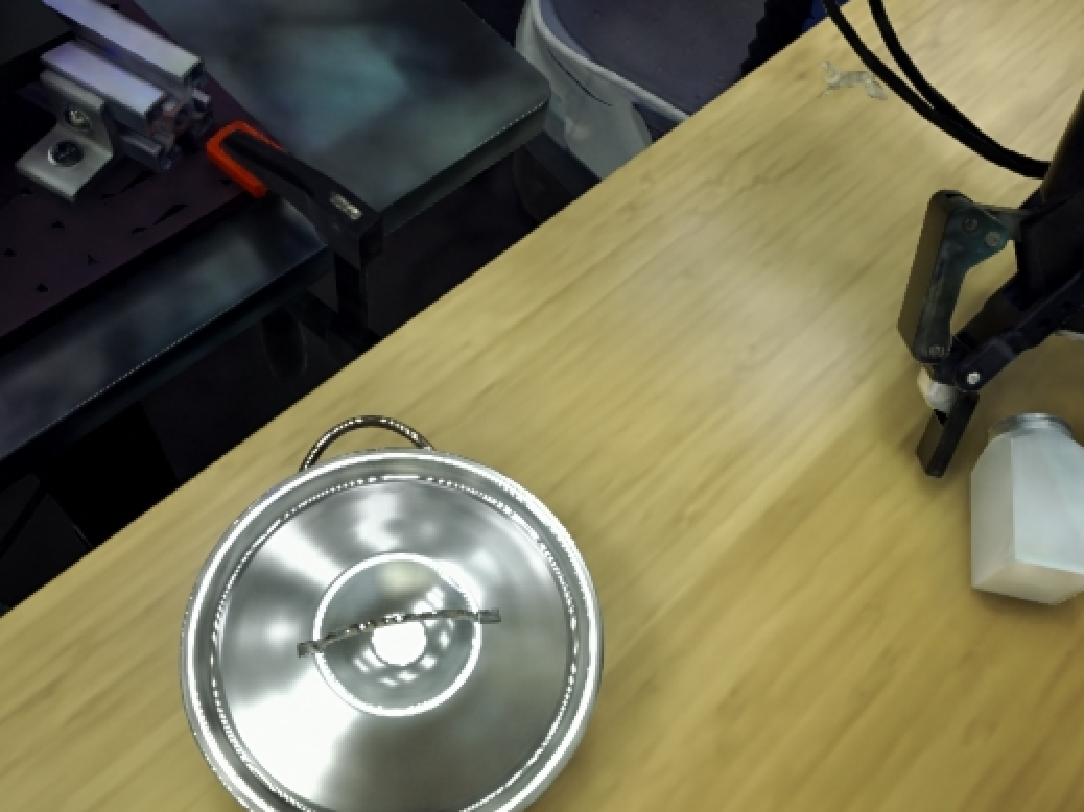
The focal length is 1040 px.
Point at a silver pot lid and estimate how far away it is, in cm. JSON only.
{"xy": [312, 637], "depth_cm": 29.6}
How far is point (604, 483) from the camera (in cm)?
39.9
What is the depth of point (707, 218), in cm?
46.4
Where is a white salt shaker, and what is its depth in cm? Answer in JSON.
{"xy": [1062, 545], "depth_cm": 37.8}
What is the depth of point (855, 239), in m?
0.472
